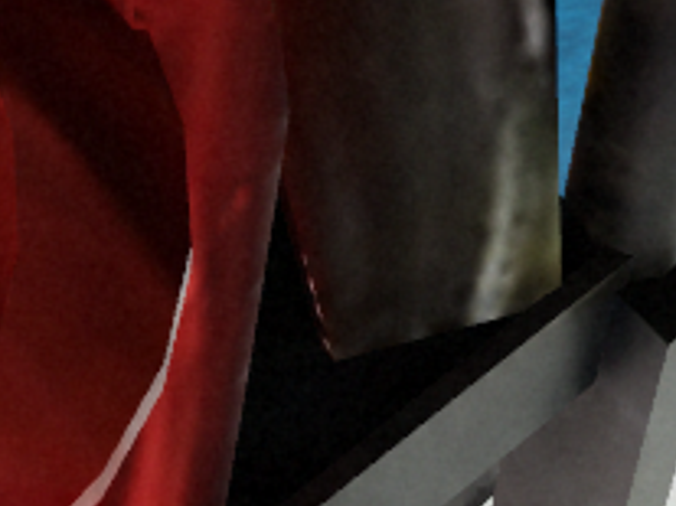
Compute the depth of the spot at (240, 155) in camera coordinates. I need it in centimeters. A rough figure will do. -> approx. 33 centimetres
What's the camera depth reading for the spot at (406, 448) in centimeters? A rough figure will do. -> approx. 36 centimetres
Estimate the distance that separates the spot at (240, 155) and the spot at (501, 321). I need it in centimeters. A rough figure will do. -> approx. 4 centimetres
What's the straight distance from the spot at (80, 112) over to the spot at (142, 223) in centimeters? A rough figure will do. -> approx. 1 centimetre
How far from the camera would you say the spot at (80, 112) is in centimeters? A rough figure will do. -> approx. 32 centimetres
